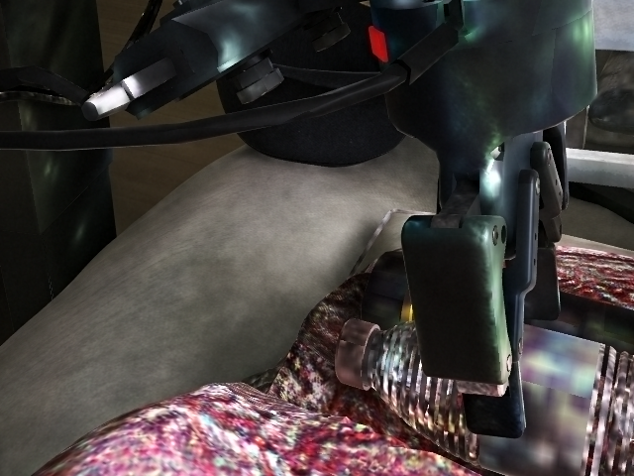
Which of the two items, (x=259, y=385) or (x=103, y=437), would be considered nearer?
(x=103, y=437)

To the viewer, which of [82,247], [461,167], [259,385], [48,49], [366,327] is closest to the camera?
[461,167]

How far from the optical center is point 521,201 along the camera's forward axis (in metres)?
0.273

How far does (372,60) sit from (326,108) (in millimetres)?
565

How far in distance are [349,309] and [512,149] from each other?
0.633 feet

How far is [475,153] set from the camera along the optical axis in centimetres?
25.4

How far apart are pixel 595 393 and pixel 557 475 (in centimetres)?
3.8

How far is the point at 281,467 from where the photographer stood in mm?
204

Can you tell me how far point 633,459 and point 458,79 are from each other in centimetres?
16.5

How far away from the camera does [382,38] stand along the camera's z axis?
25.8cm

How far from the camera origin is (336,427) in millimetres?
225

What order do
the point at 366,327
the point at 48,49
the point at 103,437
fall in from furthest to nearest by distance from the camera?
the point at 48,49 > the point at 366,327 > the point at 103,437

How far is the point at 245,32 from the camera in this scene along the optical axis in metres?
0.242

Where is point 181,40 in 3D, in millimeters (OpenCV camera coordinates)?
(-40, -59, 231)

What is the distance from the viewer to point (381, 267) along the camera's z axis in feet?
1.386

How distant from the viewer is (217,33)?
0.230m

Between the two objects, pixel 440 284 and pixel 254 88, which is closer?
pixel 440 284

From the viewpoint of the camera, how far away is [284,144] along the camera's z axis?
0.673 meters

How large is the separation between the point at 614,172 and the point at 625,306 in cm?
16.1

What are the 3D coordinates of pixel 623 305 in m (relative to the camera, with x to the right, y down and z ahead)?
(0.164, 0.036, 0.415)

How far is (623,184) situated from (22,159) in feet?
1.462

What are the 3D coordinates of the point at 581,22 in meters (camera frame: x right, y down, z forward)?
(0.083, -0.068, 0.245)

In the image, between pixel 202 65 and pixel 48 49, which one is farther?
pixel 48 49
